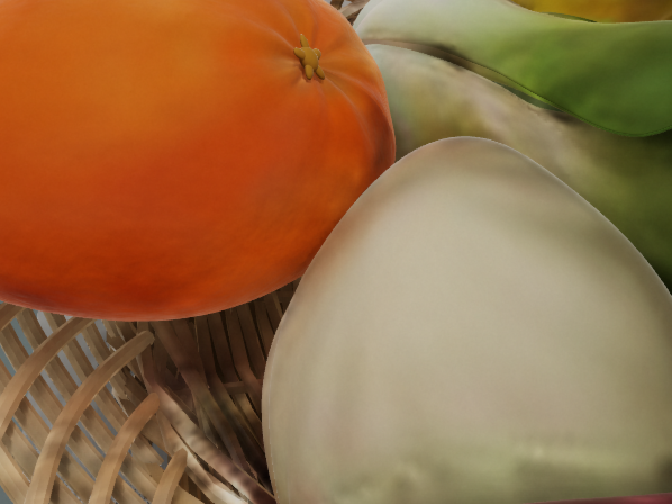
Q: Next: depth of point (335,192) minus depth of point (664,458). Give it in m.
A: Approx. 0.035 metres
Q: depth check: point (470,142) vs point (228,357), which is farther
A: Point (228,357)
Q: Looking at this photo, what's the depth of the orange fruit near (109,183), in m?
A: Approx. 0.108 metres
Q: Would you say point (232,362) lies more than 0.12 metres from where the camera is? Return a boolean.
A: True
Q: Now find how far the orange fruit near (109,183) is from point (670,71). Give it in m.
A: Approx. 0.088 metres
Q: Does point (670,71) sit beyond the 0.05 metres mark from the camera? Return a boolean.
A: True
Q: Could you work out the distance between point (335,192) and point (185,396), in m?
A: Approx. 0.064 metres
